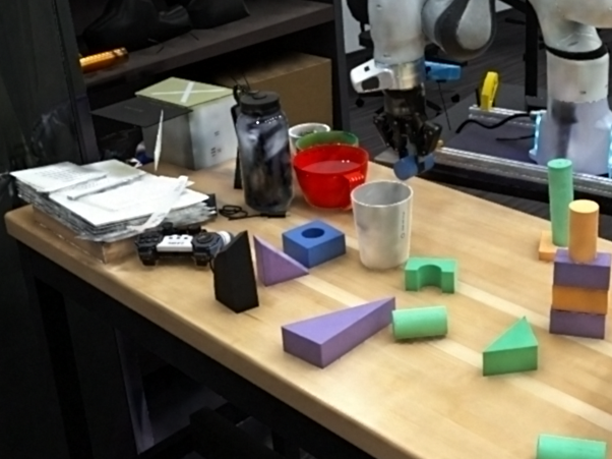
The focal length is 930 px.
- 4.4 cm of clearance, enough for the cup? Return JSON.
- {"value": false}
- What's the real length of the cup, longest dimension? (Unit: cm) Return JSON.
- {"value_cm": 14}
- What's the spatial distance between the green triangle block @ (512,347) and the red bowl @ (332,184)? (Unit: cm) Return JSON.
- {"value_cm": 57}
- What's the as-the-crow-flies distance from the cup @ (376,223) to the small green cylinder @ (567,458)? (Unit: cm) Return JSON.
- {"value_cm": 53}
